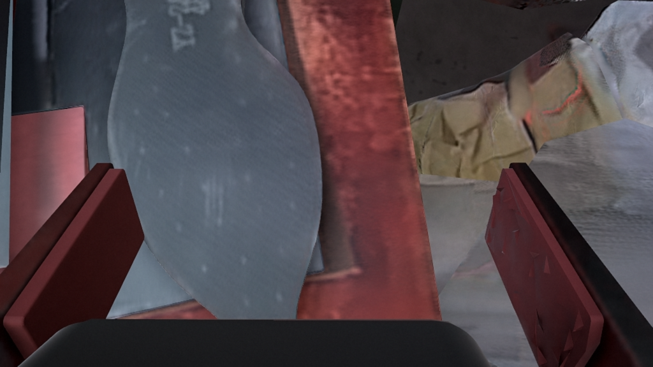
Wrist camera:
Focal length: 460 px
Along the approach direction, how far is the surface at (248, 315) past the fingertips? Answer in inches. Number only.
3.0

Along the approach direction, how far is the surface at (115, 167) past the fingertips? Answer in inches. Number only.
5.4

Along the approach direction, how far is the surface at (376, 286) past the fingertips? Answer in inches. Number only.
4.1

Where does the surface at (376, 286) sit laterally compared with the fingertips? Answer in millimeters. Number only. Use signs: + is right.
34

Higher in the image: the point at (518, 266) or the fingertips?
the fingertips

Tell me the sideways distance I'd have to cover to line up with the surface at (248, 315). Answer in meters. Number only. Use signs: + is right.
-0.039

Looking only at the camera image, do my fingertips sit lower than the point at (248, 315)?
no

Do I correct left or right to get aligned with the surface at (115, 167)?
left

